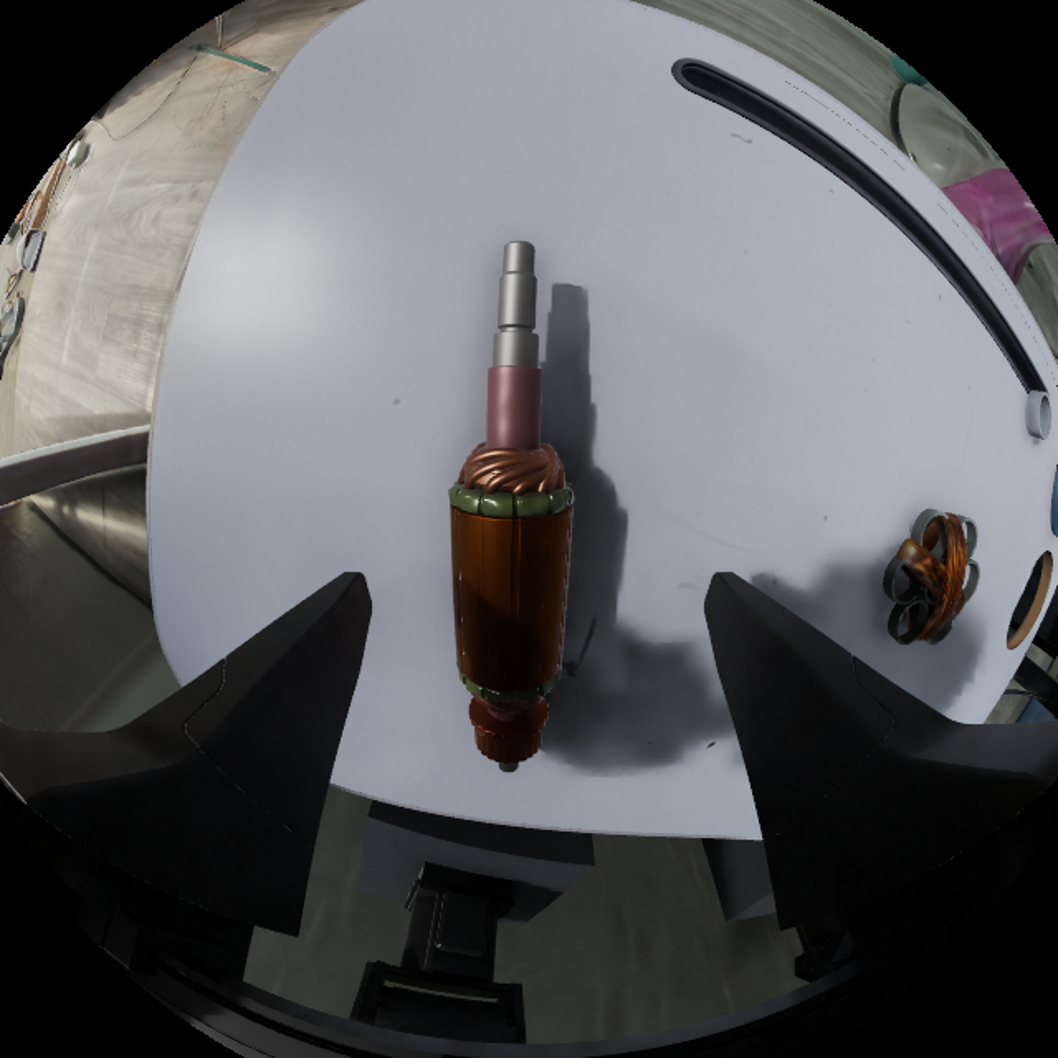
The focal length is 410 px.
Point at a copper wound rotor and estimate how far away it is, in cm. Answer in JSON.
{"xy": [506, 637], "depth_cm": 10.1}
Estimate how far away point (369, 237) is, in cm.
9.9
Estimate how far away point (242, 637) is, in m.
0.144
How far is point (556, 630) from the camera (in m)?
0.108
